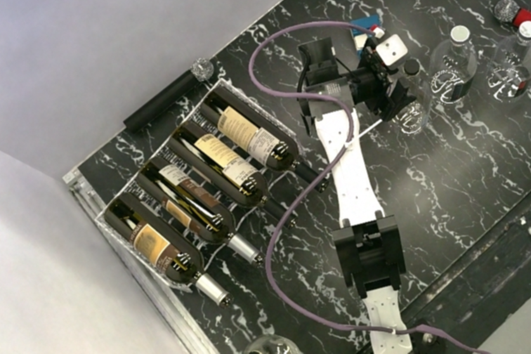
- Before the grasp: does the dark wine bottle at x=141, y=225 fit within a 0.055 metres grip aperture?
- no
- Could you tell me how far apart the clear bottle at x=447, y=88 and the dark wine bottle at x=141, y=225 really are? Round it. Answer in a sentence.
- The distance from the clear bottle at x=447, y=88 to the dark wine bottle at x=141, y=225 is 0.7 metres.
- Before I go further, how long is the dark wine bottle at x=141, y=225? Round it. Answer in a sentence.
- Along its longest axis, the dark wine bottle at x=141, y=225 measures 0.3 metres.
